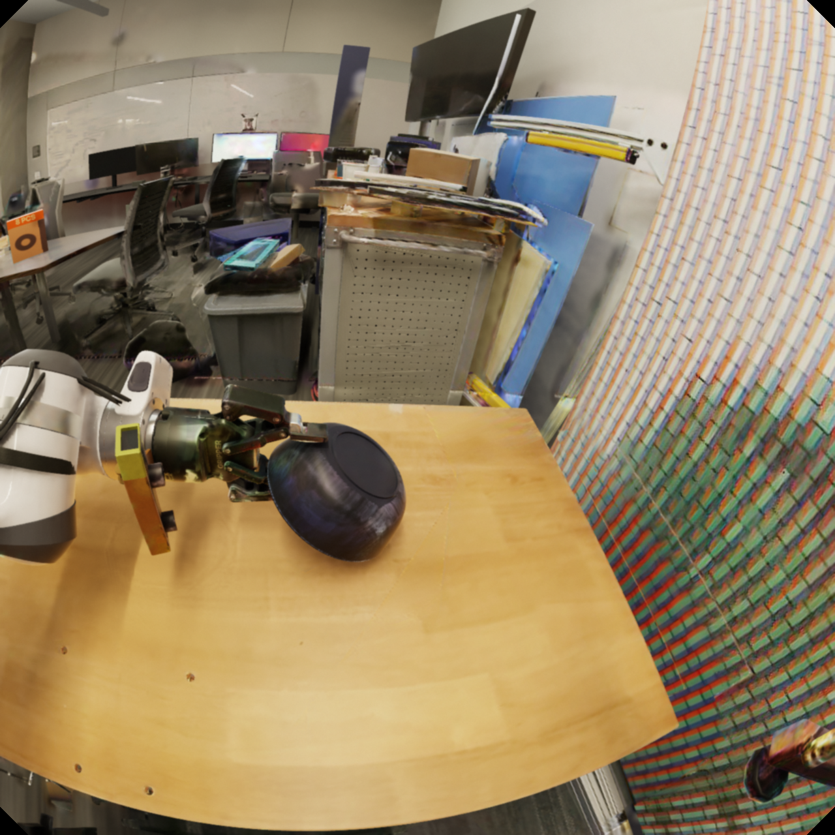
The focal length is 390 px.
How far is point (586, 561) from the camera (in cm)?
47.1
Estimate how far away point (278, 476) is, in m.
0.37
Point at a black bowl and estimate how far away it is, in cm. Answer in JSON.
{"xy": [357, 492], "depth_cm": 36.9}
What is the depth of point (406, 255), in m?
1.02
